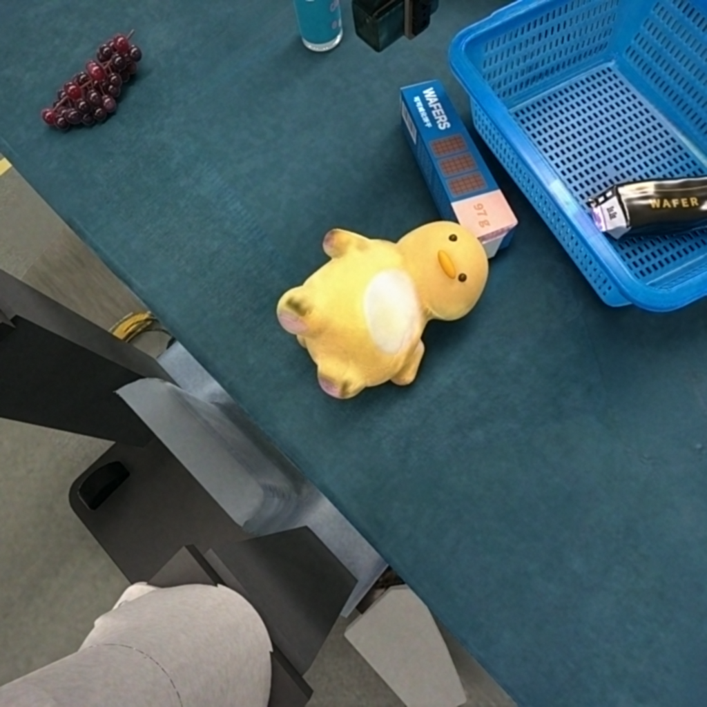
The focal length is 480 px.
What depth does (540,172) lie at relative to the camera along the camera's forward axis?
43.5 centimetres

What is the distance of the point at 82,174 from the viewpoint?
0.61 metres

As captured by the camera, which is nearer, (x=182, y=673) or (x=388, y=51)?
(x=182, y=673)

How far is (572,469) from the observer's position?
17.90 inches

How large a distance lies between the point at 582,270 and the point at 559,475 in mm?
209

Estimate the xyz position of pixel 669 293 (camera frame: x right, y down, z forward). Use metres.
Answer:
(0.254, -0.048, 0.389)

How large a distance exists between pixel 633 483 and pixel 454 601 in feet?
0.64

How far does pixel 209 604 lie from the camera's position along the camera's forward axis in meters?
0.41

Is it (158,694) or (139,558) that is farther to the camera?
(139,558)

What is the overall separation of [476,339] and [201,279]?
0.31 meters

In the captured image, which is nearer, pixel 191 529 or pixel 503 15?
pixel 503 15

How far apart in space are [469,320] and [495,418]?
0.10 metres

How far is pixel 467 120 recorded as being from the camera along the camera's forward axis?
1.908 feet

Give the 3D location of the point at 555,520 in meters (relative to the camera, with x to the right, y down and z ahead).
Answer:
(0.185, 0.153, 0.443)

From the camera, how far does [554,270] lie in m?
0.52

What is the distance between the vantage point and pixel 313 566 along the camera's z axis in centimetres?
72.6

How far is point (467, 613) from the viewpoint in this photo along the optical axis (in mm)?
428
